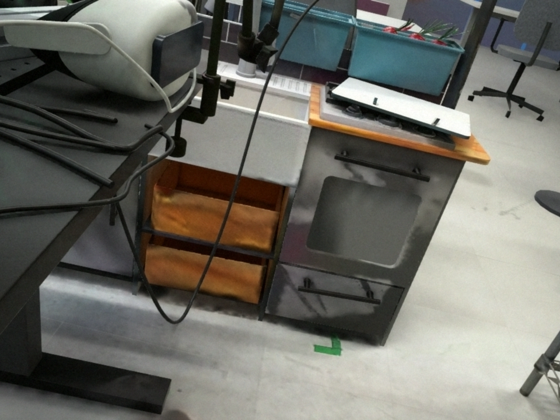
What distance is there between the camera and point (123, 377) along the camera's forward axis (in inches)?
38.86

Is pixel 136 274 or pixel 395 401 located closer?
pixel 395 401

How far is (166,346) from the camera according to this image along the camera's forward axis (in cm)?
113.7

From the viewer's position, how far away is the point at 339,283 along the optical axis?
118.9 centimetres

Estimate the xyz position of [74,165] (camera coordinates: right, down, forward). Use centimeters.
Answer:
(-14.9, -3.2, 35.0)

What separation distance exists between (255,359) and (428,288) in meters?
0.69

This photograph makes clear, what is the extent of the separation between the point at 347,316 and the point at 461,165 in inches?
18.76

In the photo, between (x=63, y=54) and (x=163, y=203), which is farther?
(x=163, y=203)

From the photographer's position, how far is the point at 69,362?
3.251 feet

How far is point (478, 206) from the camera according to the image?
88.15 inches

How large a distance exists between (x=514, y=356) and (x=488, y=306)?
0.21 metres

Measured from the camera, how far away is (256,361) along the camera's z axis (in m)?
1.15

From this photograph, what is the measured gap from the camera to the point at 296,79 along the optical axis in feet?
4.00

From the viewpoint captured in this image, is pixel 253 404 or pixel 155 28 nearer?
pixel 155 28

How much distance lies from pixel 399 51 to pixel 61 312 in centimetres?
101.8

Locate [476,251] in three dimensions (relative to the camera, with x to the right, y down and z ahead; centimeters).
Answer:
(76.5, 16.0, 186.0)

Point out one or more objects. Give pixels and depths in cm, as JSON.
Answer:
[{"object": "white board", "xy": [377, 97], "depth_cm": 106.7}, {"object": "teal planter box", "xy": [390, 67], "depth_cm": 115.6}]

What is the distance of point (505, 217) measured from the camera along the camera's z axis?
86.43 inches
